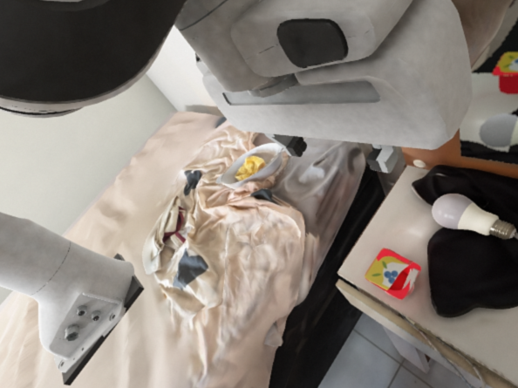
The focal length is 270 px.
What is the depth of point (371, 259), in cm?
51.2
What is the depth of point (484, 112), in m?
0.376
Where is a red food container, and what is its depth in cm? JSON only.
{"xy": [386, 274], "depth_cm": 43.2}
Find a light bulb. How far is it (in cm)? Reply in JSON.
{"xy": [445, 210], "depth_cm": 43.6}
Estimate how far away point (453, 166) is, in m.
0.497
